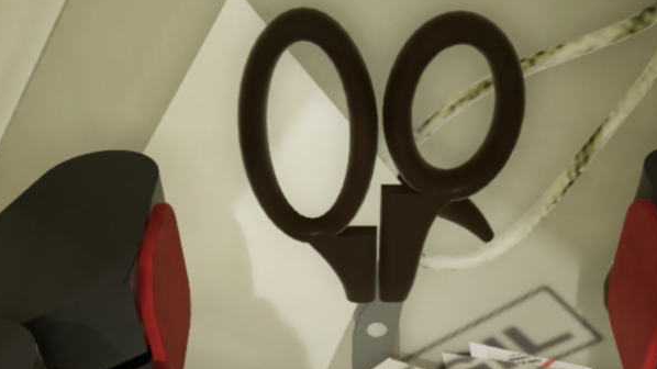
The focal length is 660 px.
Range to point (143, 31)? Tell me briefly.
It's roughly 15.4 cm from the lens.

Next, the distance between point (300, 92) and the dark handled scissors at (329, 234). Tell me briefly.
Estimated: 3.8 cm.

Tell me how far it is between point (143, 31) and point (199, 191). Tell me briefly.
That's roughly 4.2 cm.

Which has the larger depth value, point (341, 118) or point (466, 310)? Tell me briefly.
It would be point (466, 310).

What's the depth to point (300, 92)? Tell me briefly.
About 15.5 cm.

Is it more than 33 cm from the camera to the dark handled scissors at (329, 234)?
No.

